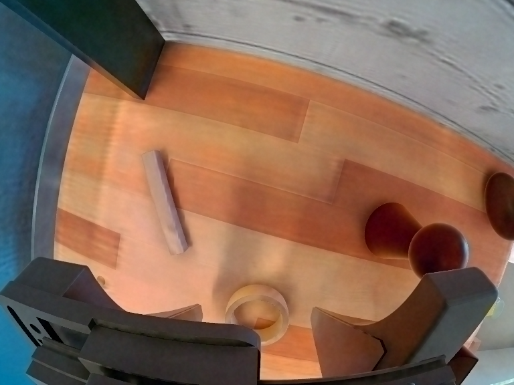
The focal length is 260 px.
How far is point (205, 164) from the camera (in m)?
0.162
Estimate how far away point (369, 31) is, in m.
0.092
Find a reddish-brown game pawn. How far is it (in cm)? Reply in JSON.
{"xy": [413, 242], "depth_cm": 11.0}
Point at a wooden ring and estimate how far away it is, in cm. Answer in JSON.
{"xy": [250, 293], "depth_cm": 15.3}
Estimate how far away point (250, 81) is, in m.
0.157
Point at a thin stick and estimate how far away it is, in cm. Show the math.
Location: (160, 192)
Edge pixels: (154, 205), (173, 199)
Span in the image = √((173 - 154)² + (205 - 199)²) = 20 px
Physical span ≈ 1.2 cm
Depth = focal length × physical span / span in the image = 260 × 1.2 / 20 = 15.6 cm
